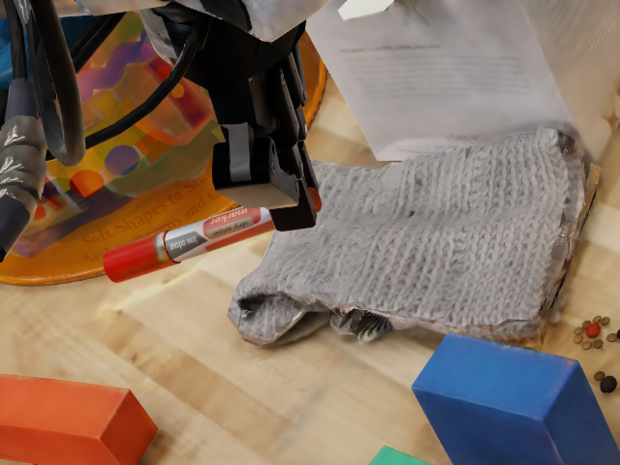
What's the z-distance of the grey knitted cloth located at (511, 197) from the camera? About 92.2 cm
Is pixel (168, 461) located more distant from the camera compared to pixel (272, 202)? Yes
what depth is the marker located at (230, 225) at About 83.5 cm
Say how far the marker located at (230, 225) is from the grey knitted cloth located at (511, 197). About 17.9 cm
